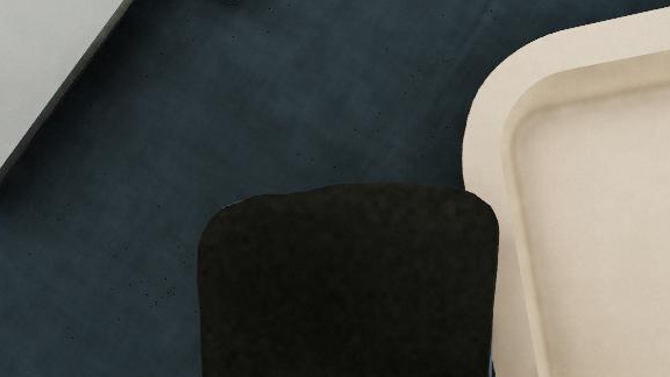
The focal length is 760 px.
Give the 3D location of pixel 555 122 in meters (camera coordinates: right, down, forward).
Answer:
(0.063, -0.019, 0.217)

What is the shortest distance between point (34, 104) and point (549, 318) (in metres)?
0.155

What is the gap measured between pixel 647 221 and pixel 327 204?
12.4 cm

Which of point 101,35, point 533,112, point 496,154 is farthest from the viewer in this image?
point 533,112

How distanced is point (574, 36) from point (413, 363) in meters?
0.083

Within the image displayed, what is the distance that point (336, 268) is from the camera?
0.137 meters

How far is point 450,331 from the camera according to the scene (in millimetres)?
138

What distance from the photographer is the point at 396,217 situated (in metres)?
0.134

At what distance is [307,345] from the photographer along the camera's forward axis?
0.140m

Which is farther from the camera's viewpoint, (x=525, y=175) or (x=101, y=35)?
(x=525, y=175)

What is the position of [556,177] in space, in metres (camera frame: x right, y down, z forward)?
(0.064, -0.003, 0.218)

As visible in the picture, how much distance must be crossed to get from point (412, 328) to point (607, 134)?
109mm

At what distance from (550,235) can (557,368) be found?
1.55 inches

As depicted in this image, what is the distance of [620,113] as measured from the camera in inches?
8.51

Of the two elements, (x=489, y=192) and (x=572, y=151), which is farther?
(x=572, y=151)

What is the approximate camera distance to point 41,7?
0.606 ft

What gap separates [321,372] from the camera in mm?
140

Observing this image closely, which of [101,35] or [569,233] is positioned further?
[569,233]

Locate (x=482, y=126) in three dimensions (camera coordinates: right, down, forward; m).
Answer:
(0.033, -0.014, 0.172)

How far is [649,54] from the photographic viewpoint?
6.70 inches

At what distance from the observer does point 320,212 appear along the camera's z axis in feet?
0.444

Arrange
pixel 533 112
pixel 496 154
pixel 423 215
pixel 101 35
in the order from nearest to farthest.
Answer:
pixel 423 215
pixel 496 154
pixel 101 35
pixel 533 112
